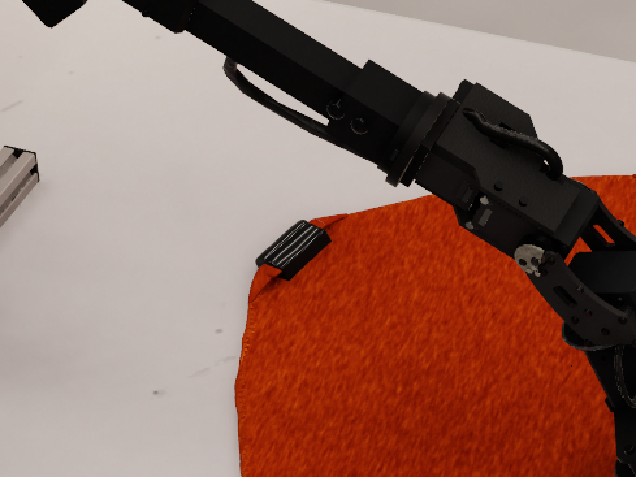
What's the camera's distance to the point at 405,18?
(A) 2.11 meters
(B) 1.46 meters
A
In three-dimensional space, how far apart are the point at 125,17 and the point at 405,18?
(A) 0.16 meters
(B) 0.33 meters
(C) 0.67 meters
A
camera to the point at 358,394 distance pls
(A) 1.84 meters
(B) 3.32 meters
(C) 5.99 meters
A
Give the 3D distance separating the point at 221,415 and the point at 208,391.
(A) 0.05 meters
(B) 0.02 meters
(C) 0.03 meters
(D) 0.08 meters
B
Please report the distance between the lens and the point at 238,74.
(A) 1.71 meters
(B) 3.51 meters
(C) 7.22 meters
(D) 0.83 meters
A
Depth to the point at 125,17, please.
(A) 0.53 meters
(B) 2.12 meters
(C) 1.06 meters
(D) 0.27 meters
B
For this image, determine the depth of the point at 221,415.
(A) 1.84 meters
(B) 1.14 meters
A
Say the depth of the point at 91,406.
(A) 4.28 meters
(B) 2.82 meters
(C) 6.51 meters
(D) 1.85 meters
D
